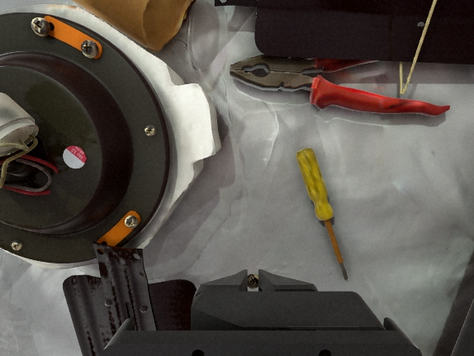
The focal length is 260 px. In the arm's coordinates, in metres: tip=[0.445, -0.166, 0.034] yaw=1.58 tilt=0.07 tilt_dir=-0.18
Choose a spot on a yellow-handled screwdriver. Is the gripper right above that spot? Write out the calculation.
Yellow-handled screwdriver: pixel (315, 192)
Spot straight below the gripper: (251, 232)
Gap right in the picture ≈ 0.061 m
Gap up in the picture ≈ 0.045 m
Picture right, in the arm's axes = (cos(yaw), sin(yaw)) = (cos(1.58), sin(1.58)) = (-0.009, 1.000)
Picture up, in the arm's axes = (-sin(yaw), cos(yaw)) = (-1.000, -0.009)
Move = gap right × picture right + gap up × picture up = 0.061 × (-0.009, 1.000) + 0.045 × (-1.000, -0.009) = (-0.046, 0.061) m
New position = tip + move = (0.445, -0.166) + (-0.046, 0.061) = (0.399, -0.105) m
Distance to move = √((-0.046)² + 0.061²) = 0.076 m
Lined up (within 0.02 m)? 0.076 ≥ 0.02, so no
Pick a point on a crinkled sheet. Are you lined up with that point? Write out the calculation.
Crinkled sheet: pixel (270, 187)
Spot straight below the gripper: (251, 232)
Gap right in the picture ≈ 0.018 m
Gap up in the picture ≈ 0.049 m
Picture right, in the arm's axes = (cos(yaw), sin(yaw)) = (cos(1.58), sin(1.58)) = (-0.009, 1.000)
Picture up, in the arm's axes = (-sin(yaw), cos(yaw)) = (-1.000, -0.009)
Move = gap right × picture right + gap up × picture up = 0.018 × (-0.009, 1.000) + 0.049 × (-1.000, -0.009) = (-0.049, 0.018) m
New position = tip + move = (0.445, -0.166) + (-0.049, 0.018) = (0.396, -0.148) m
Distance to move = √((-0.049)² + 0.018²) = 0.052 m
Lined up (within 0.02 m)? 0.052 ≥ 0.02, so no
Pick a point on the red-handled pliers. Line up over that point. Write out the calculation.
Red-handled pliers: pixel (286, 74)
Spot straight below the gripper: (251, 232)
Gap right in the picture ≈ 0.030 m
Gap up in the picture ≈ 0.153 m
Picture right, in the arm's axes = (cos(yaw), sin(yaw)) = (cos(1.58), sin(1.58)) = (-0.009, 1.000)
Picture up, in the arm's axes = (-sin(yaw), cos(yaw)) = (-1.000, -0.009)
Move = gap right × picture right + gap up × picture up = 0.030 × (-0.009, 1.000) + 0.153 × (-1.000, -0.009) = (-0.153, 0.029) m
New position = tip + move = (0.445, -0.166) + (-0.153, 0.029) = (0.292, -0.137) m
Distance to move = √((-0.153)² + 0.029²) = 0.156 m
Lined up already (within 0.02 m)? 0.156 ≥ 0.02, so no
